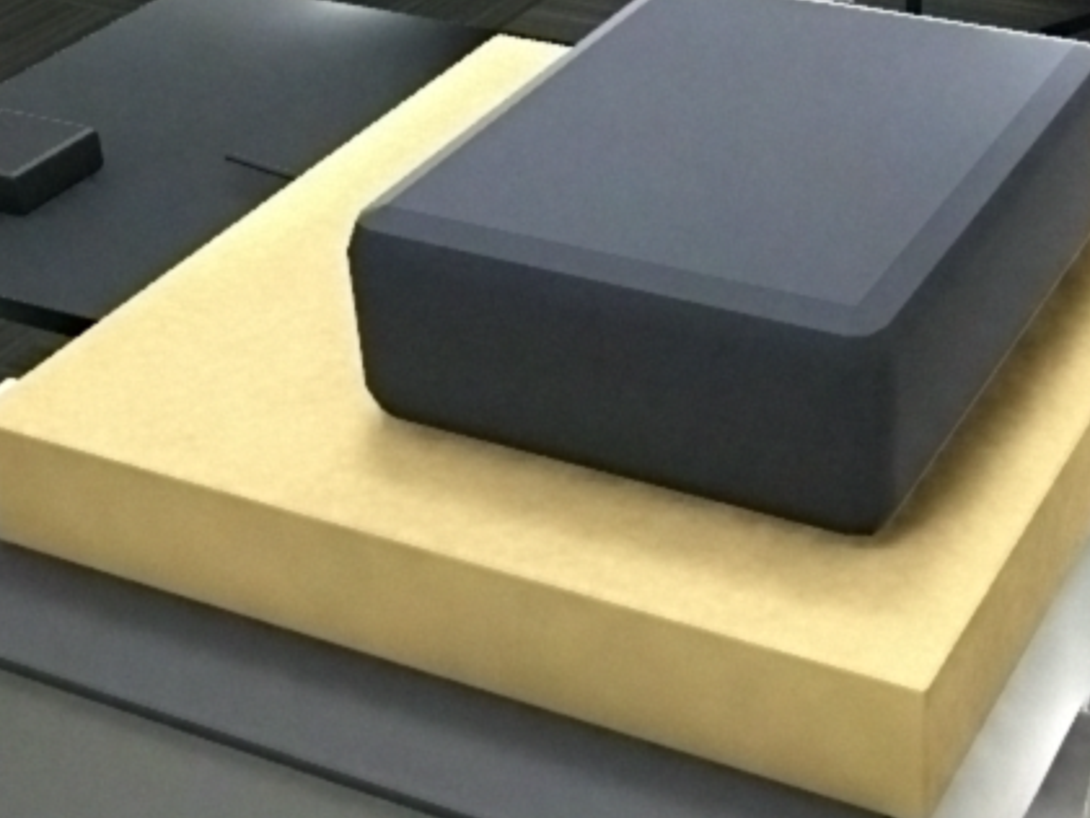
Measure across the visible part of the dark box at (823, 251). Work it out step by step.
Real span ~ 18.3 cm
Edges: (437, 151), (1039, 307)
Span in pixels = sqrt((1039 - 437)**2 + (307 - 151)**2) = 622 px
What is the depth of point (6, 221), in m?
2.020
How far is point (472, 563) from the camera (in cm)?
59.3
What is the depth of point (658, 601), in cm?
57.5
